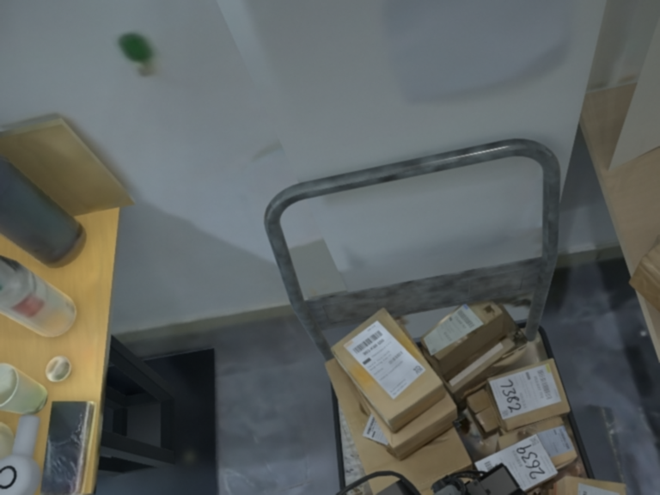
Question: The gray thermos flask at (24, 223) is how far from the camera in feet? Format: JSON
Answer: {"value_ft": 3.6}

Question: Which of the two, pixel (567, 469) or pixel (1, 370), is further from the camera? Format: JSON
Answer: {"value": "pixel (567, 469)"}

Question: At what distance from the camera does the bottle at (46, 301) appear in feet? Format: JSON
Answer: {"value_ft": 3.6}

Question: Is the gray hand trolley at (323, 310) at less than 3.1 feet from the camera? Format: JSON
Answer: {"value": false}

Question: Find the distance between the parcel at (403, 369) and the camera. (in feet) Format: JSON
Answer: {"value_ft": 3.7}

